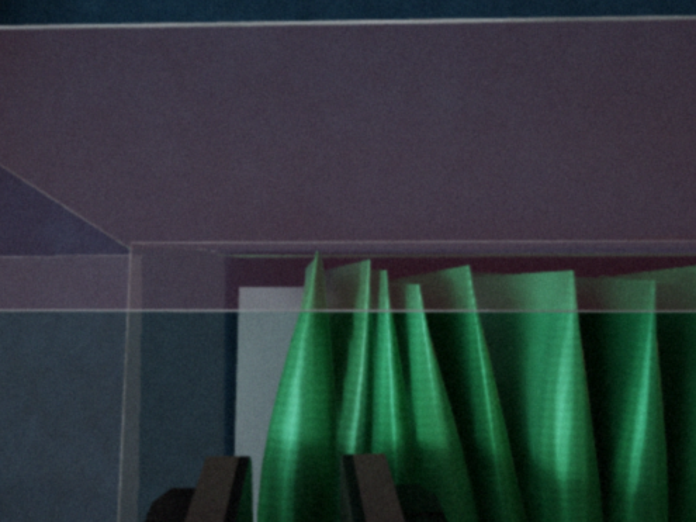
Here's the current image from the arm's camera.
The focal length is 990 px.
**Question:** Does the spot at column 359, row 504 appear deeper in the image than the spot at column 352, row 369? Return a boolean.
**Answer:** false

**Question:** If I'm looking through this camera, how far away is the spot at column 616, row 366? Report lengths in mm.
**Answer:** 168 mm

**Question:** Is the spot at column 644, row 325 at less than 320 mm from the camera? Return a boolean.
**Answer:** true

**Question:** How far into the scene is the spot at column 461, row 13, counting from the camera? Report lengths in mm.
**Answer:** 250 mm

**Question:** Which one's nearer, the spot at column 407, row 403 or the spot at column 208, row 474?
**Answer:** the spot at column 208, row 474

